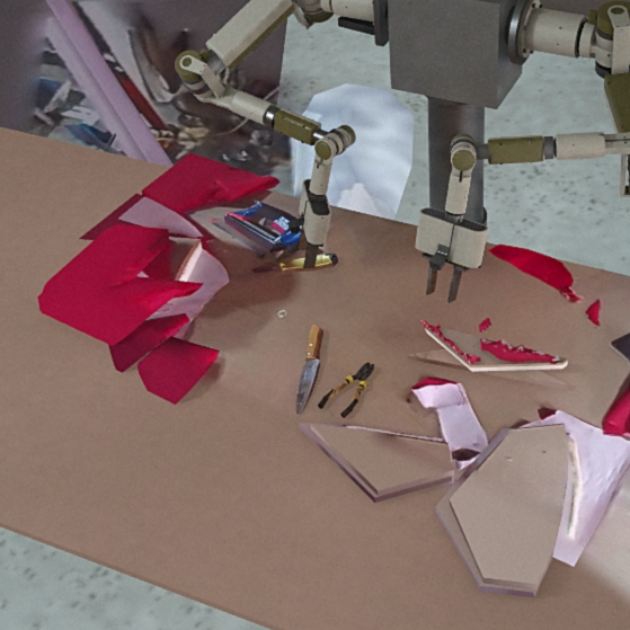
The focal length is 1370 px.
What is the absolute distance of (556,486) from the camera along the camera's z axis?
2.700 m

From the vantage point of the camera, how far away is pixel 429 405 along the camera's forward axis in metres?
2.930

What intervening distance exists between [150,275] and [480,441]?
3.077 feet

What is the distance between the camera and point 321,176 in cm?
314.2

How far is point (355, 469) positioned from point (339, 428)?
11.9 centimetres

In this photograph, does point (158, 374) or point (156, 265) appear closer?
point (158, 374)

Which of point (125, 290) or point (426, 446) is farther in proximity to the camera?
point (125, 290)

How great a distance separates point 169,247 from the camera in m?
3.385

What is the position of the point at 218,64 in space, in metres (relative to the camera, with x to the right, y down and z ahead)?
(-0.227, -0.587, 3.224)

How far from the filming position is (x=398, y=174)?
5.057 metres

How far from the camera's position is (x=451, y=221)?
2835 millimetres

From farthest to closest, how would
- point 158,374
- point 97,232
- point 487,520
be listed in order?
point 97,232 > point 158,374 > point 487,520

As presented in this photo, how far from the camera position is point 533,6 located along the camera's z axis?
120.22 inches

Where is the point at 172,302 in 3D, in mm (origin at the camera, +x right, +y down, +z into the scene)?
(-339, -30, 3263)

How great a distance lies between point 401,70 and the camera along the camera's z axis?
3.228m

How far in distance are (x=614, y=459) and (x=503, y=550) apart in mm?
354

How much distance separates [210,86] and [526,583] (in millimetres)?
1391
